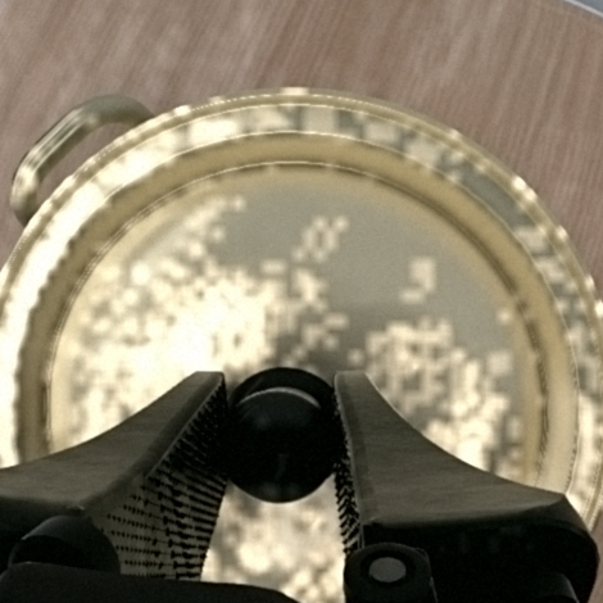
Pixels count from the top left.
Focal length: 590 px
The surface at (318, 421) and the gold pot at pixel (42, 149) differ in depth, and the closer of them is the surface at (318, 421).
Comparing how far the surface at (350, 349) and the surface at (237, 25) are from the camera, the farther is the surface at (237, 25).
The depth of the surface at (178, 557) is 3 inches.
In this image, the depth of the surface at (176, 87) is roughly 10 inches.
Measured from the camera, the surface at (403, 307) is 5 inches away.
